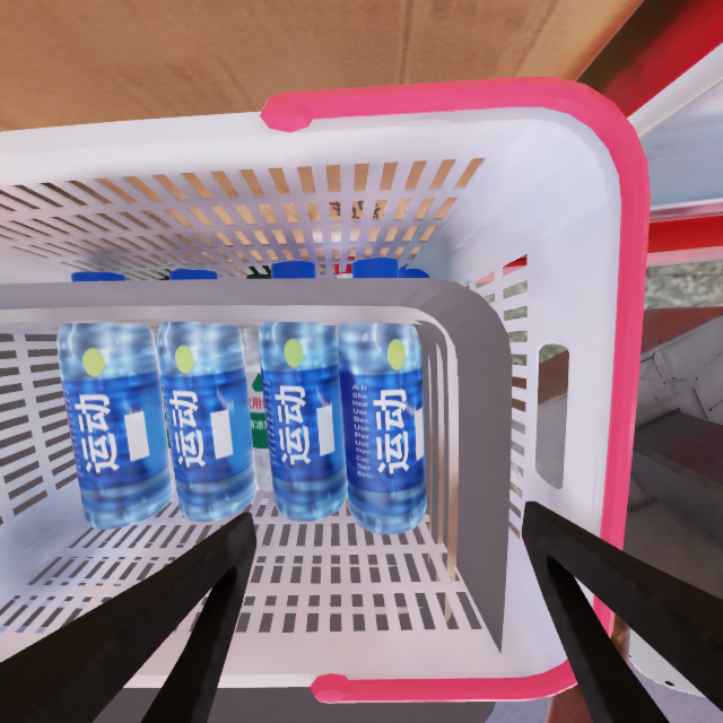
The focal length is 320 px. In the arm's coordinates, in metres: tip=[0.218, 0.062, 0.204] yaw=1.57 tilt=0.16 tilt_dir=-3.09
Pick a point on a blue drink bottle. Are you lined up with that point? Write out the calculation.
Blue drink bottle: pixel (390, 403)
Where the gripper would land: (381, 406)
Gap right in the image ≈ 0.006 m
Gap up in the image ≈ 0.002 m
Image right, in the arm's axes = (cos(yaw), sin(yaw)) = (cos(1.57), sin(1.57)) = (0.001, 1.000)
Image up, in the arm's axes = (-sin(yaw), cos(yaw)) = (-1.000, 0.001)
Move = gap right · image right + gap up · image up = 0.006 · (0.001, 1.000) + 0.002 · (-1.000, 0.001) = (-0.002, 0.006) m
New position = tip + move = (0.218, 0.062) + (-0.002, 0.006) = (0.216, 0.068) m
Length of the move = √((-0.002)² + 0.006²) = 0.006 m
Lined up (within 0.02 m)? 0.006 < 0.02, so yes
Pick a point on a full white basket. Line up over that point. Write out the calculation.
Full white basket: pixel (559, 189)
Where the gripper would land: (381, 406)
Gap right in the image ≈ 0.088 m
Gap up in the image ≈ 0.122 m
Image right, in the arm's axes = (cos(yaw), sin(yaw)) = (cos(1.57), sin(1.57)) = (0.001, 1.000)
Image up, in the arm's axes = (-sin(yaw), cos(yaw)) = (-1.000, 0.001)
Move = gap right · image right + gap up · image up = 0.088 · (0.001, 1.000) + 0.122 · (-1.000, 0.001) = (-0.122, 0.088) m
New position = tip + move = (0.218, 0.062) + (-0.122, 0.088) = (0.096, 0.150) m
Length of the move = √((-0.122)² + 0.088²) = 0.150 m
Already lined up (within 0.02 m)? 0.150 ≥ 0.02, so no
